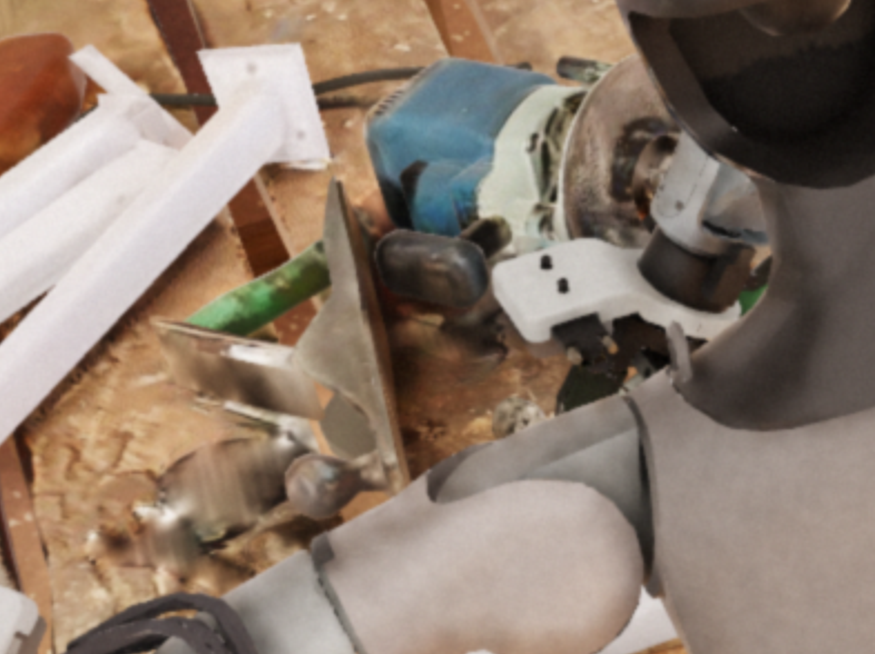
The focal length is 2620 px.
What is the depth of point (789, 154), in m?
0.910
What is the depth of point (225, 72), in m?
1.716
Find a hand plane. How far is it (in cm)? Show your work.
Position in the image: (337, 341)
Endpoints: (199, 391), (384, 329)
Size in pixels = sqrt((384 - 199)^2 + (391 - 329)^2) = 195 px
Actual size ≈ 11.8 cm
Depth = focal length * actual size / size in pixels = 2620 * 11.8 / 195 = 158.5 cm
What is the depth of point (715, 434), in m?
0.878
